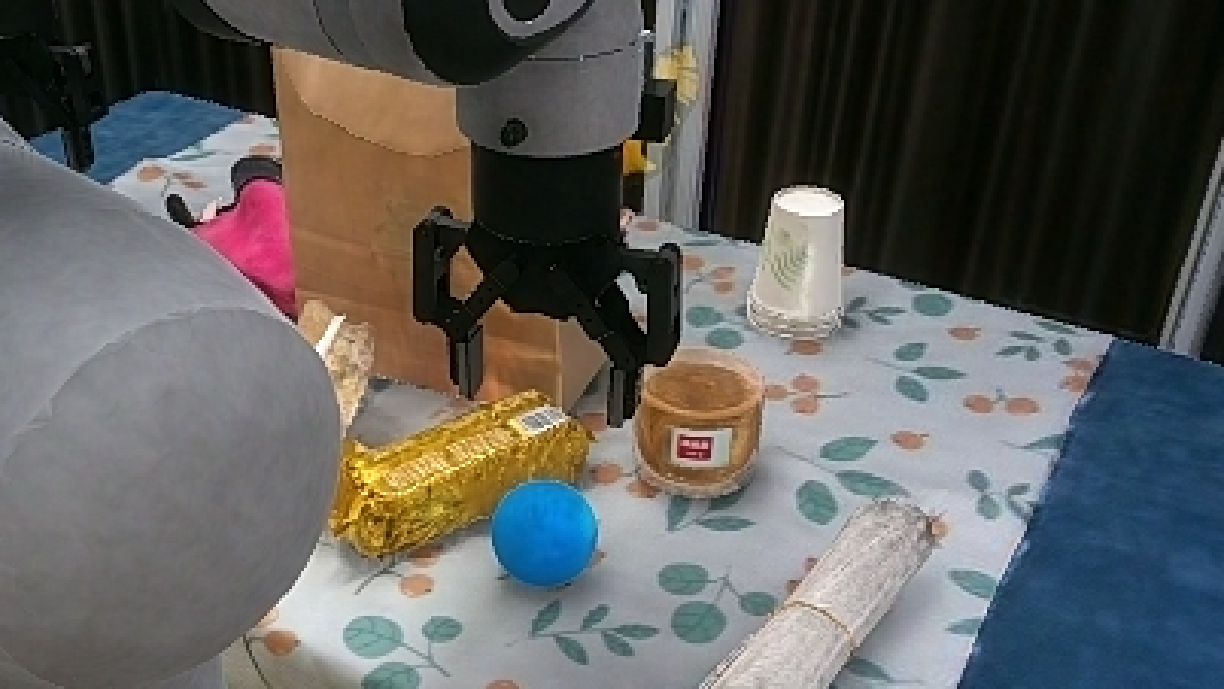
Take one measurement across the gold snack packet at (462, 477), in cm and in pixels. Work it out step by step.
Physical span: about 6.2 cm
Opposite edges: (442, 425), (478, 518)
Apparent span = sqrt((478 - 442)^2 + (518 - 425)^2) = 100 px
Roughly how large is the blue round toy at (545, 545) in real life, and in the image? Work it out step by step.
Physical span: about 6.0 cm
Opposite edges: (545, 480), (545, 585)
Apparent span = 585 - 480 = 105 px
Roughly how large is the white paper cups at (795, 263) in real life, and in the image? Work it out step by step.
Physical span: about 10.2 cm
Opposite edges: (795, 188), (795, 321)
Apparent span = 321 - 188 = 133 px
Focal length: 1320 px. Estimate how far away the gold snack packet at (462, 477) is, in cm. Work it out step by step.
Depth = focal length * physical span / apparent span = 1320 * 6.2 / 100 = 81.8 cm
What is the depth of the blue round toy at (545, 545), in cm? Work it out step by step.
Depth = focal length * physical span / apparent span = 1320 * 6.0 / 105 = 75.4 cm
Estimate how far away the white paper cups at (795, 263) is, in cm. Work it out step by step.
Depth = focal length * physical span / apparent span = 1320 * 10.2 / 133 = 101.2 cm
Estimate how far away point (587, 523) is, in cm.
75.9
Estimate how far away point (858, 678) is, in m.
0.72
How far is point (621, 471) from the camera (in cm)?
87.9
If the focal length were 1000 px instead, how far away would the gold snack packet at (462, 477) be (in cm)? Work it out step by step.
Depth = focal length * physical span / apparent span = 1000 * 6.2 / 100 = 62.0 cm
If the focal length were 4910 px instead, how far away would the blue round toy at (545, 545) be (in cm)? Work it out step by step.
Depth = focal length * physical span / apparent span = 4910 * 6.0 / 105 = 280.6 cm
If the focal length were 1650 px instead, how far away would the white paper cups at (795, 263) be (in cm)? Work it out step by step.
Depth = focal length * physical span / apparent span = 1650 * 10.2 / 133 = 126.5 cm
